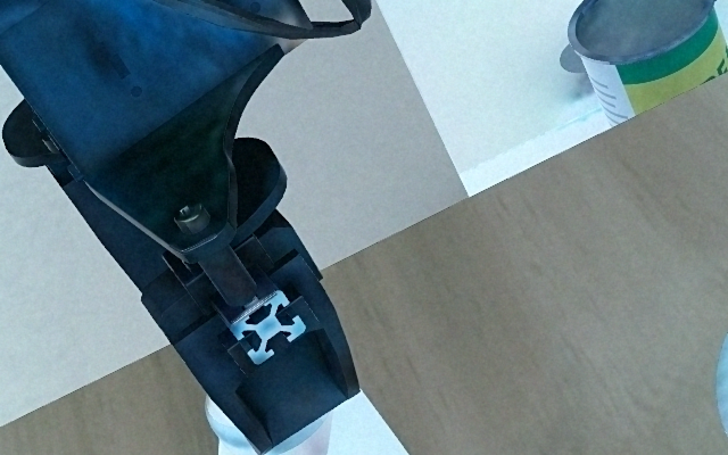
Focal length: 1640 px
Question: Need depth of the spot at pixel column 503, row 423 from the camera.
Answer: 0.401 meters

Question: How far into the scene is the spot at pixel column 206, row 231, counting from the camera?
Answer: 0.258 meters

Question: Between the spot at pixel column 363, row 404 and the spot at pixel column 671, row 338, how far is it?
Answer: 0.088 meters

